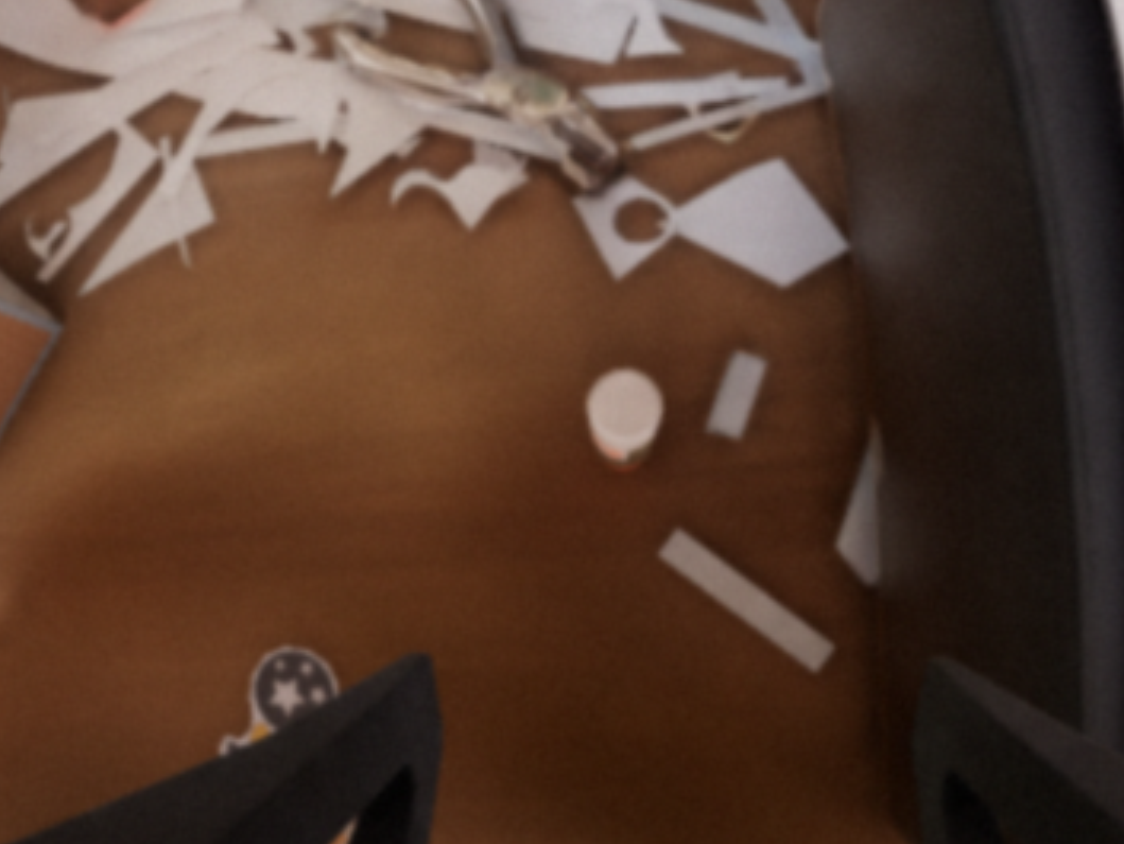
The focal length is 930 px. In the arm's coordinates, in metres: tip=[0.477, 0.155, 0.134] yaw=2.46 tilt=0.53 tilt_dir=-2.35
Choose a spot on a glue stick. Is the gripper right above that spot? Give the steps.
Glue stick: pixel (622, 441)
Spot straight below the gripper: (640, 610)
Gap right in the picture ≈ -0.007 m
Gap up in the picture ≈ 0.045 m
Picture right, in the arm's axes = (cos(yaw), sin(yaw)) = (cos(2.46), sin(2.46)) = (-0.777, 0.630)
Picture up, in the arm's axes = (-sin(yaw), cos(yaw)) = (-0.630, -0.777)
Move = gap right × picture right + gap up × picture up = -0.007 × (-0.777, 0.630) + 0.045 × (-0.630, -0.777) = (-0.023, -0.039) m
Goal = tip + move = (0.477, 0.155) + (-0.023, -0.039) = (0.454, 0.116) m
Distance to move = √((-0.023)² + (-0.039)²) = 0.045 m
Lined up (within 0.02 m)? 0.045 ≥ 0.02, so no
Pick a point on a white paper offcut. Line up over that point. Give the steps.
White paper offcut: pixel (176, 224)
Spot straight below the gripper: (640, 610)
Gap right in the picture ≈ -0.173 m
Gap up in the picture ≈ 0.137 m
Picture right, in the arm's axes = (cos(yaw), sin(yaw)) = (cos(2.46), sin(2.46)) = (-0.777, 0.630)
Picture up, in the arm's axes = (-sin(yaw), cos(yaw)) = (-0.630, -0.777)
Move = gap right × picture right + gap up × picture up = -0.173 × (-0.777, 0.630) + 0.137 × (-0.630, -0.777) = (0.048, -0.215) m
Goal = tip + move = (0.477, 0.155) + (0.048, -0.215) = (0.525, -0.060) m
Distance to move = √(0.048² + (-0.215)²) = 0.220 m
Lined up already (within 0.02 m)? 0.220 ≥ 0.02, so no
